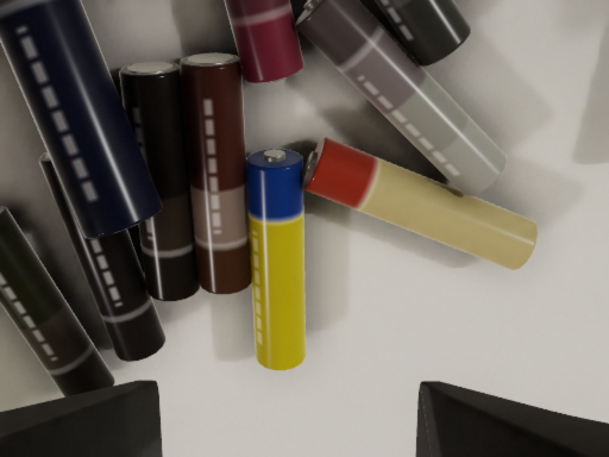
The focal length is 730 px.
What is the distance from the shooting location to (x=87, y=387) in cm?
14.8

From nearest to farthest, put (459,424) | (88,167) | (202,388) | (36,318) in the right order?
(459,424) → (88,167) → (36,318) → (202,388)

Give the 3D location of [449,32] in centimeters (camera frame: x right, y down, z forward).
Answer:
(2.3, -3.1, 11.7)

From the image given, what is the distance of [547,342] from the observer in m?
0.156

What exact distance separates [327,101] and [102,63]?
0.040m

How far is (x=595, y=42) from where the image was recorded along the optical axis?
0.128 metres

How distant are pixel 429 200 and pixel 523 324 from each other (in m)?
0.042

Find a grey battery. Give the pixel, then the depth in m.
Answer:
(462, 138), 0.125 m

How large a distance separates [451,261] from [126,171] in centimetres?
6.7

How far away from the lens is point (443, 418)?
76 millimetres

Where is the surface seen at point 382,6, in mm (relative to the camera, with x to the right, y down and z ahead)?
(12, -36, 118)

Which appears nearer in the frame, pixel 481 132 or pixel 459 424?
pixel 459 424

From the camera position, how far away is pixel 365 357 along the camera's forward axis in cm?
15.7

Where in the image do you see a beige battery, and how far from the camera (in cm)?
[507,237], 13.3 cm

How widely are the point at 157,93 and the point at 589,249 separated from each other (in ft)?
0.291

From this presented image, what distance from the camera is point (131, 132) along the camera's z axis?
12.0 cm

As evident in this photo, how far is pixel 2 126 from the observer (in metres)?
0.134

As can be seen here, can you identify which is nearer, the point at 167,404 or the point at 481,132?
the point at 481,132

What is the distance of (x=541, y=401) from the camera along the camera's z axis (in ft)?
0.534
